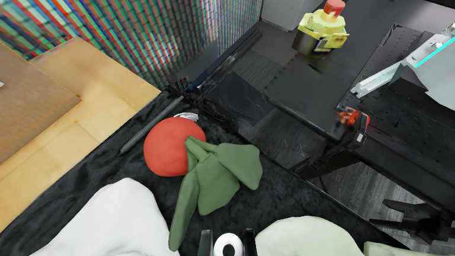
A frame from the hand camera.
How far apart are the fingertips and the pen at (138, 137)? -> 20.6 cm
